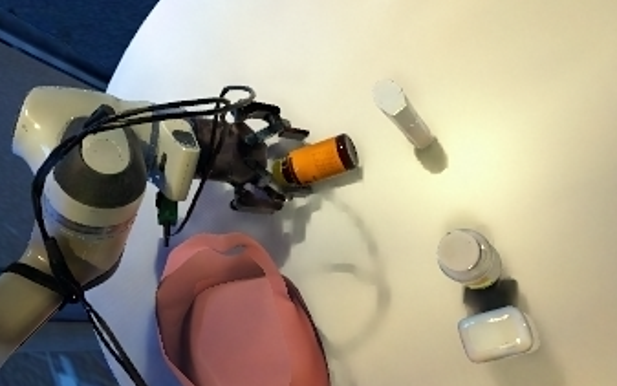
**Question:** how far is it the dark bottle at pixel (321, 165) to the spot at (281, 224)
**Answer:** 10.9 centimeters

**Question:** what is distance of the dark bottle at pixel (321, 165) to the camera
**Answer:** 69.2 centimeters

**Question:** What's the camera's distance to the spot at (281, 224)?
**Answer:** 74.8 centimeters

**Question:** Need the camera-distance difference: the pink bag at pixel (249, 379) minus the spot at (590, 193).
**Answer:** 11.8 centimeters

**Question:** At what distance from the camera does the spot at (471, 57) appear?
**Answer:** 68.8 centimeters

